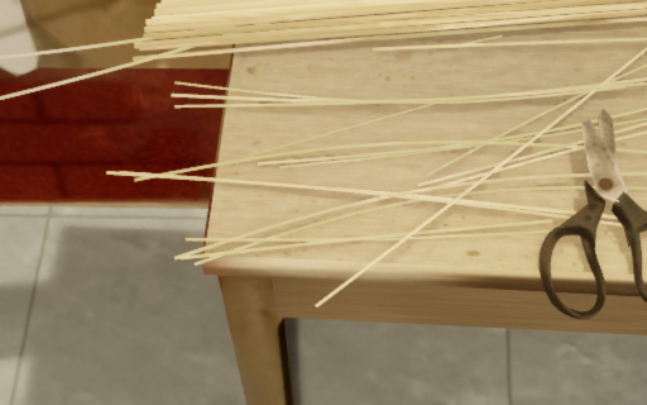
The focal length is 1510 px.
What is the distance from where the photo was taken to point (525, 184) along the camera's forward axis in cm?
117.3

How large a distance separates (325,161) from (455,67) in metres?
0.146

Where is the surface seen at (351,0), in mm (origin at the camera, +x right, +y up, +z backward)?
(24, 171, -1276)

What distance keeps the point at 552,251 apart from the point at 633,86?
18.4cm

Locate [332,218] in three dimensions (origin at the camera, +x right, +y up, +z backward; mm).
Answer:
(7, -12, -1157)

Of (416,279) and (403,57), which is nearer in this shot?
(416,279)

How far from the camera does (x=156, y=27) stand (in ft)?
4.153

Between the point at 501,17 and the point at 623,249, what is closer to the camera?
the point at 623,249

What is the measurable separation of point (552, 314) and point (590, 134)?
14.3 centimetres

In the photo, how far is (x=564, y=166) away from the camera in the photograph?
118.2 centimetres

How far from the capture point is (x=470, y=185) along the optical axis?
3.853 ft

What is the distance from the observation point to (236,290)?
1.179 m

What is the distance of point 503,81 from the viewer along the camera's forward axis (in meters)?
1.241

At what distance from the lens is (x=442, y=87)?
123.9 cm

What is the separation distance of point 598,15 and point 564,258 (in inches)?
9.73

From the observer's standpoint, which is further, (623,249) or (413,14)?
(413,14)

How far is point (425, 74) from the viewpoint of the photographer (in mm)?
1249
